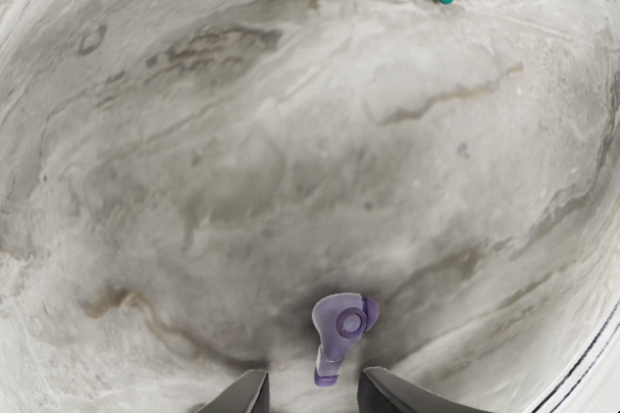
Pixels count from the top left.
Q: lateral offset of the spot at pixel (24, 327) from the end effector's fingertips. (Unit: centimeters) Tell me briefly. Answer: For the spot at pixel (24, 327): 13.3 centimeters left.
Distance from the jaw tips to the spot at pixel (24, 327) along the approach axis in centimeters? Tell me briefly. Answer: 0.6 centimeters along the approach axis.
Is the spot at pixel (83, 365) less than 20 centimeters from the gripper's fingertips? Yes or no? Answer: yes
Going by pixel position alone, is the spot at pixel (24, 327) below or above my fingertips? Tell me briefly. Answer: The spot at pixel (24, 327) appears above the fingertips in the picture.
